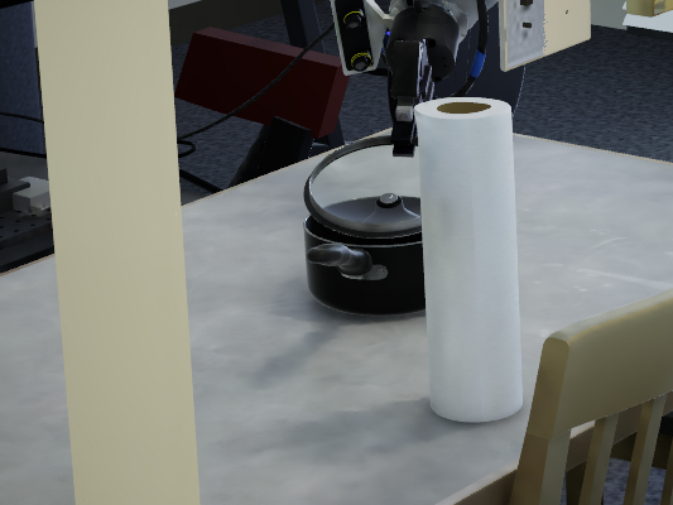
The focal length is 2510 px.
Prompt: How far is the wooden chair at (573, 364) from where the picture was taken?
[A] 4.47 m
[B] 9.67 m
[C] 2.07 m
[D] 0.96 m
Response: [C]

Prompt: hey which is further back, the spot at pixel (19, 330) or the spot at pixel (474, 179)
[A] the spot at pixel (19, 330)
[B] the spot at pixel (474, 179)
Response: [A]

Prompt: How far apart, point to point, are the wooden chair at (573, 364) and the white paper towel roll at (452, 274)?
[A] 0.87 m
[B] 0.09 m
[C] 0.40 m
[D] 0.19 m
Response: [D]

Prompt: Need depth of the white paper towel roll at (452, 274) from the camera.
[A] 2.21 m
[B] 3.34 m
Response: [A]

